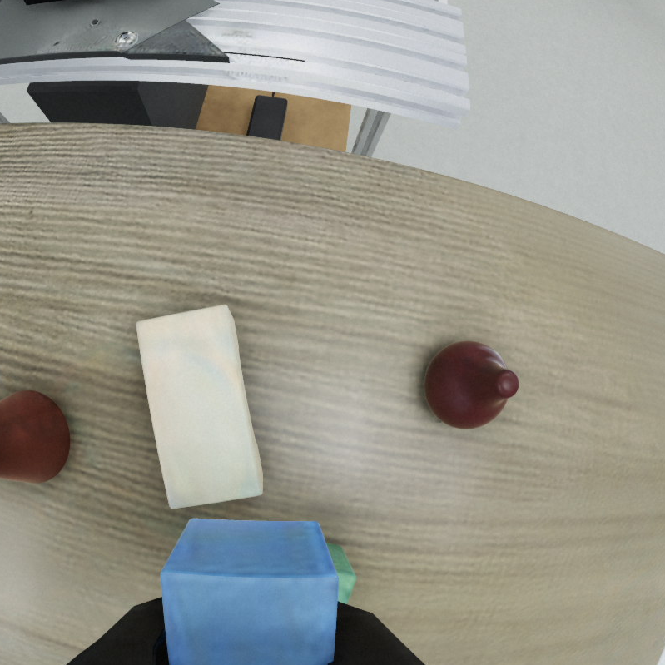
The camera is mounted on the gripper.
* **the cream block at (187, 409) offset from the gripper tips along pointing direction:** 45 millimeters
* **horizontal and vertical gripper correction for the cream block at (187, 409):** left: 21 millimeters / up: 51 millimeters
